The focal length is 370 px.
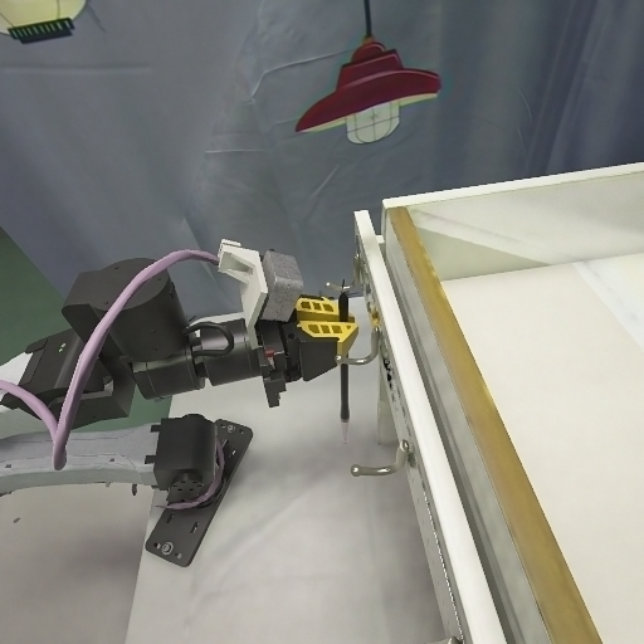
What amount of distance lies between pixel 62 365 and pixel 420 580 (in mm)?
457

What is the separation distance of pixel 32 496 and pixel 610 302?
3.824 ft

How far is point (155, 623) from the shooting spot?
1.491 feet

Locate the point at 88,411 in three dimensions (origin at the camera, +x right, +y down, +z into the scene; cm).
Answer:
(-19.3, 7.4, 31.0)

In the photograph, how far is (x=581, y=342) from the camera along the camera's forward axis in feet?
0.871

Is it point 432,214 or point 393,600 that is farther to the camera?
point 393,600

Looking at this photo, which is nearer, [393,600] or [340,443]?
[393,600]

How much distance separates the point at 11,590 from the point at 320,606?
0.739 m

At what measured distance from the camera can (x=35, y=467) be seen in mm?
406

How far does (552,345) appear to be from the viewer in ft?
0.875

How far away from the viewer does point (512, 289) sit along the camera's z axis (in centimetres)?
30.7

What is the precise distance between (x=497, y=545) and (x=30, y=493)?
3.642 ft

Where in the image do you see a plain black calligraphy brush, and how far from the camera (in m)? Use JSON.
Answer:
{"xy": [346, 415], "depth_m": 0.483}

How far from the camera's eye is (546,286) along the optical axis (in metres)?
0.305

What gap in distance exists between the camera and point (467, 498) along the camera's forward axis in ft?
0.565

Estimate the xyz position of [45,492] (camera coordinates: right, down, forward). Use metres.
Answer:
(-0.653, 0.403, 0.885)

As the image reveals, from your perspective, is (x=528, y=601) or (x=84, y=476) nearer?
(x=528, y=601)

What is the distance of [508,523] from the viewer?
0.427 ft
